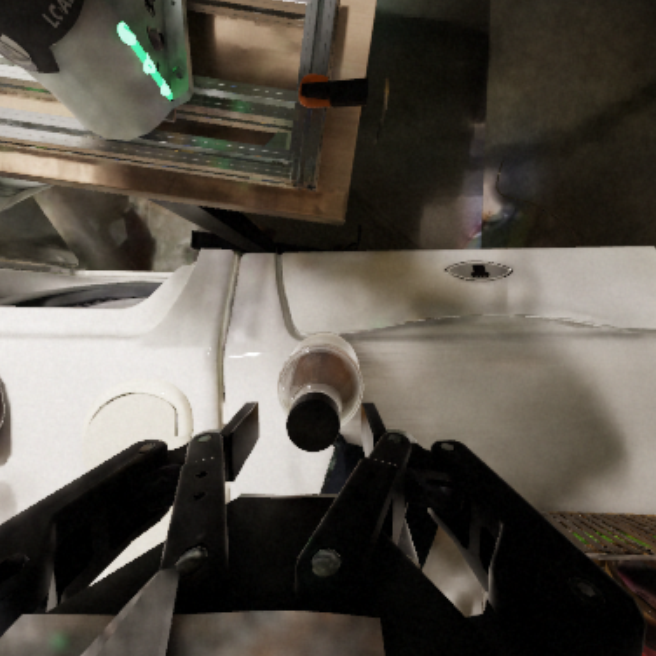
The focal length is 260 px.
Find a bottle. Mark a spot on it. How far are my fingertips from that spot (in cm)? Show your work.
Where the fingertips would meet: at (311, 417), depth ≈ 15.3 cm
Bottle: at (344, 377), depth ≈ 18.3 cm
Ahead = object depth - fingertip depth = 18.3 - 15.3 = 3.0 cm
Right of the fingertips ≈ 2.0 cm
Down from the fingertips ≈ -1.5 cm
Straight-line distance = √(ahead² + right² + down²) = √(3.0² + 2.0² + (-1.5)²) = 3.9 cm
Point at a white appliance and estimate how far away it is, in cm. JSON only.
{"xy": [492, 280], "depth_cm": 36.7}
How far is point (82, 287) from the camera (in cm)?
72.4
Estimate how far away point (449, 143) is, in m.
1.17
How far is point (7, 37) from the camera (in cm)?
21.0
